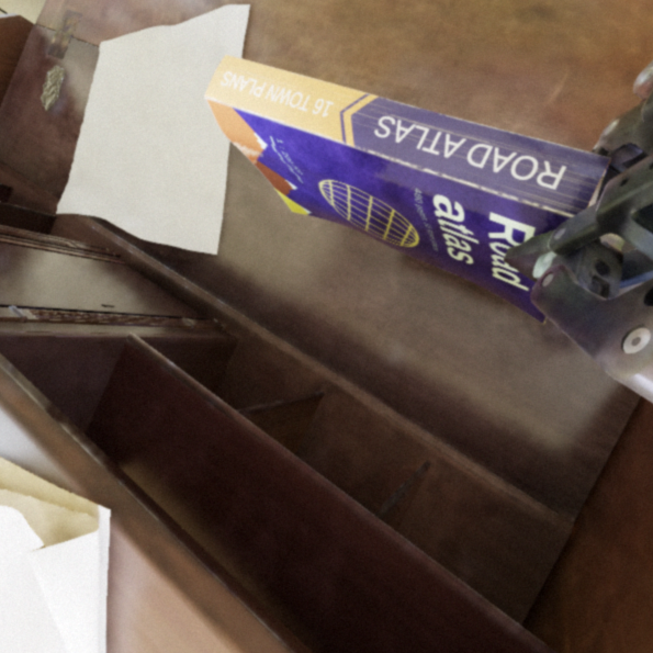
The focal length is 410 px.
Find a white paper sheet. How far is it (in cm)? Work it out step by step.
Location: (164, 178)
Edges: (136, 236), (169, 26)
Size in the image = √((169 − 136)² + (236 − 26)²) = 213 px
Real size ≈ 28.0 cm
Distance from the camera = focal length × real size / size in the image = 410 × 28.0 / 213 = 53.9 cm
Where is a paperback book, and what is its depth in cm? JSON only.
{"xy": [345, 173], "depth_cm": 19.4}
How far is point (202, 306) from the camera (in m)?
0.471
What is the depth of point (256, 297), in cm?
45.3
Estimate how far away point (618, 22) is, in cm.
35.8
